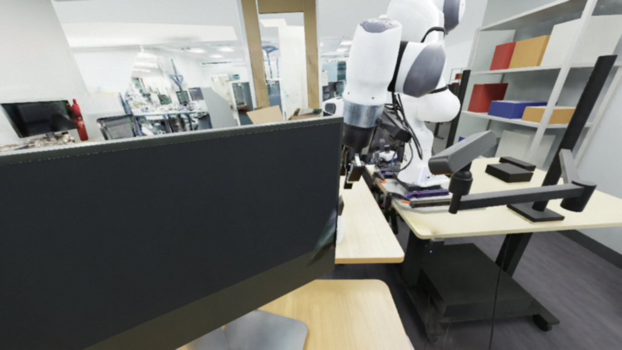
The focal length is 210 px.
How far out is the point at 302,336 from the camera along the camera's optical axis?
0.49 m

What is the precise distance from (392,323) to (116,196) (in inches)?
24.27

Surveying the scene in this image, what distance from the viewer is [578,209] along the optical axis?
0.42m

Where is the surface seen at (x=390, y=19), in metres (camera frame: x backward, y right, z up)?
(-0.356, 0.136, 0.266)

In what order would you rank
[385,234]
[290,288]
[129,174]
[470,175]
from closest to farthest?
[129,174], [470,175], [290,288], [385,234]

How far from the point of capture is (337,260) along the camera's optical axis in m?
0.61

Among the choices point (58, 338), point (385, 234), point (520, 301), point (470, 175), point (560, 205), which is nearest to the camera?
point (58, 338)

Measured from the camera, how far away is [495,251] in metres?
1.69

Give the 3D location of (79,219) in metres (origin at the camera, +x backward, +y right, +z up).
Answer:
(-0.199, -0.222, -0.043)

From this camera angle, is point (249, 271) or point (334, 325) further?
point (334, 325)

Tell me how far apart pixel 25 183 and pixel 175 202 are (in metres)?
0.11

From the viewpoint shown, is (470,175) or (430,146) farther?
(430,146)

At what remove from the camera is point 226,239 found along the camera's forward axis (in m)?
0.29

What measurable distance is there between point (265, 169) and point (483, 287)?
150.2 cm

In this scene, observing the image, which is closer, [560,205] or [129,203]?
[129,203]

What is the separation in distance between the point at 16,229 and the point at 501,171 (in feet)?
4.98

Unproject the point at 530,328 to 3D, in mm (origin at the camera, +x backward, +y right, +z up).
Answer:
(-1161, 1225, -855)

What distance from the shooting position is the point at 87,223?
0.20m

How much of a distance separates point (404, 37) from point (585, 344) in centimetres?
179.6

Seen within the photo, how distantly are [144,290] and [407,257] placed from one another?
1.34 meters

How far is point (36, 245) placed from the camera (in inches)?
7.52

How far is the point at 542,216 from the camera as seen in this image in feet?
2.49

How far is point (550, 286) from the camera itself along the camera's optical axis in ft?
4.56
